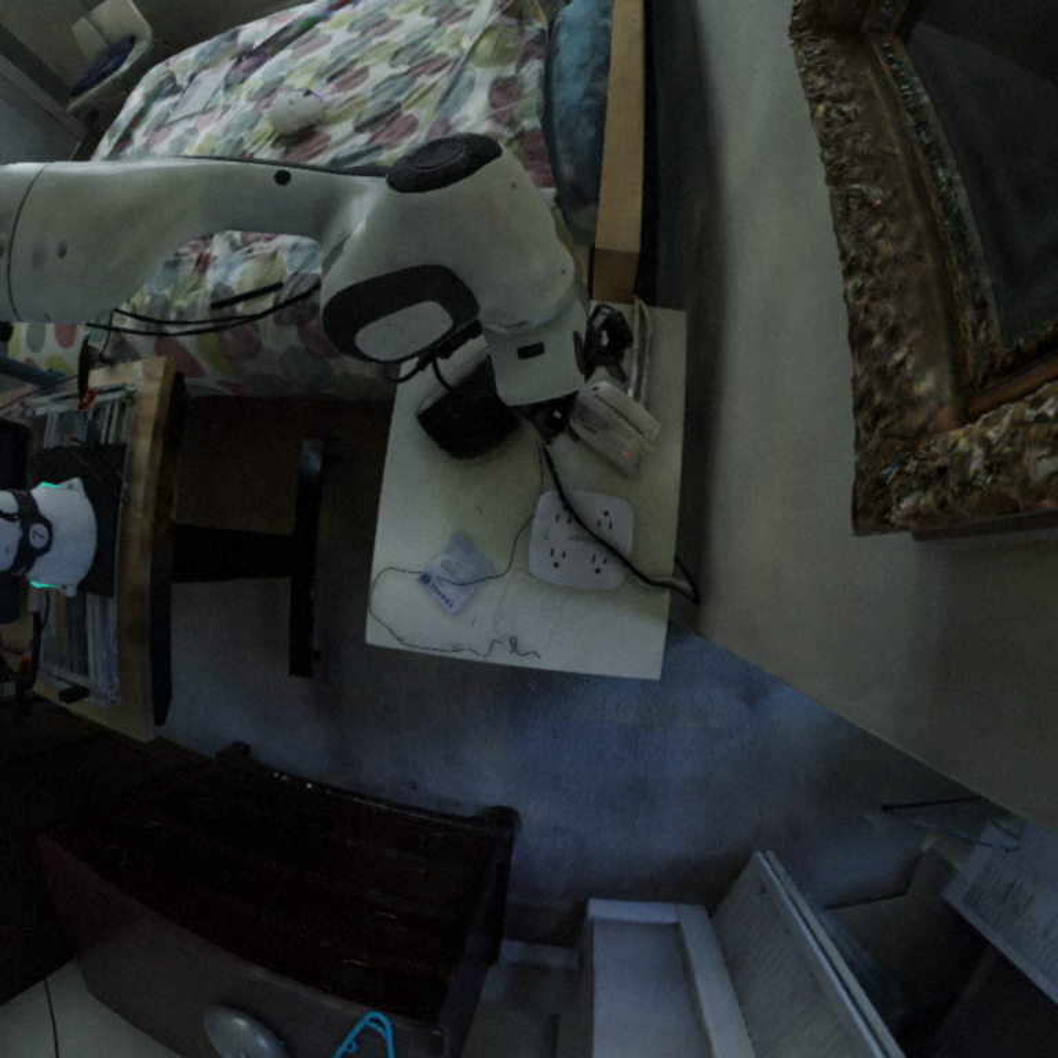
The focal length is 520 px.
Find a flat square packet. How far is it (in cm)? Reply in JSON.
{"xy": [451, 562], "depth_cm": 59.8}
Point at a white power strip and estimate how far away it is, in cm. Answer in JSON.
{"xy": [554, 535], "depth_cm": 55.3}
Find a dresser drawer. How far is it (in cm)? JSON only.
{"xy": [298, 854], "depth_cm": 86.7}
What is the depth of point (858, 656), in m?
0.225
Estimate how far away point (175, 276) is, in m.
0.997
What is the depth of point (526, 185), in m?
0.269
